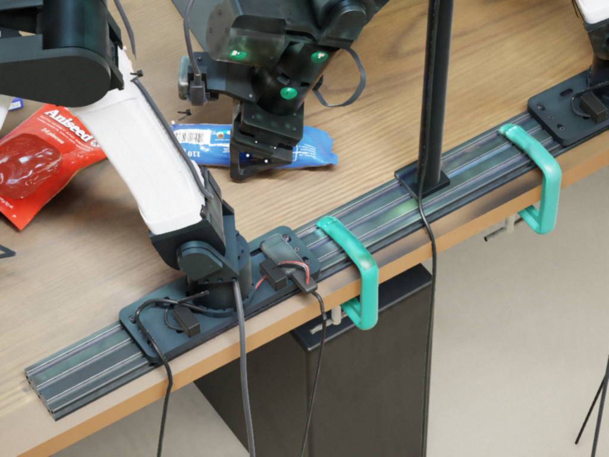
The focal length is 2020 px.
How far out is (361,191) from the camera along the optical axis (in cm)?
210.3

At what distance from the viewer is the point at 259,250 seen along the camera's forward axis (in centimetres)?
202.1

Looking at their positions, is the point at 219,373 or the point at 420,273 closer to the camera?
the point at 420,273

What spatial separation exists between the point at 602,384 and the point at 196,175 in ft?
3.10

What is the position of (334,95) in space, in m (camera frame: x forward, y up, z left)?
(2.190, 0.144, -0.033)

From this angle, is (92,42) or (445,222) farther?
(445,222)

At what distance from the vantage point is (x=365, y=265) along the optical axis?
2.00 m

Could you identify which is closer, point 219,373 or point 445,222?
point 445,222

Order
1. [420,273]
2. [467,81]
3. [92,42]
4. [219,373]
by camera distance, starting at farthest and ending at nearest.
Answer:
[219,373], [420,273], [467,81], [92,42]

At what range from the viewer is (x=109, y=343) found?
1961 millimetres

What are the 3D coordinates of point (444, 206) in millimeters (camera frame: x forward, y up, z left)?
(2065, 23, -143)

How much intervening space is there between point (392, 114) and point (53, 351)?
1.513 ft

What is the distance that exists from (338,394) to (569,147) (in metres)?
0.51

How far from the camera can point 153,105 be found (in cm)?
177.3

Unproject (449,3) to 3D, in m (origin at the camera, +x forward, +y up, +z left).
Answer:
(1.855, 0.207, -0.133)

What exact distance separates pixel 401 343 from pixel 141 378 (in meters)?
0.59

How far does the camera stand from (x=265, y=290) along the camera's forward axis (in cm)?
198.5

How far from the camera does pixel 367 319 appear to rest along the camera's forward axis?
2.05 meters

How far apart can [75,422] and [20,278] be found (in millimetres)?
188

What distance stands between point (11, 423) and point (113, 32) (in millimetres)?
422

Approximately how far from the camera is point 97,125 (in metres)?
1.75

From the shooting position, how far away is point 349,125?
85.11 inches

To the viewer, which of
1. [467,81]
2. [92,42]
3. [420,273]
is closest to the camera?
[92,42]
